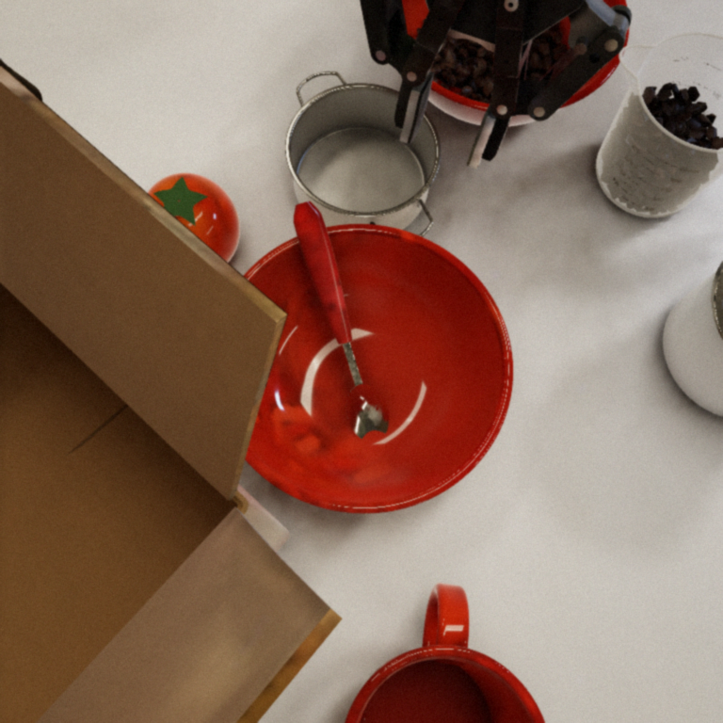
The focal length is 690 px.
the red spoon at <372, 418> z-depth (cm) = 40.7
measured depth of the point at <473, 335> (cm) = 39.6
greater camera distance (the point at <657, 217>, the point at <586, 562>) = point at <657, 217>
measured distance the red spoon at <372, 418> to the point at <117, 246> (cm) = 25.5
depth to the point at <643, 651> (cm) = 38.1
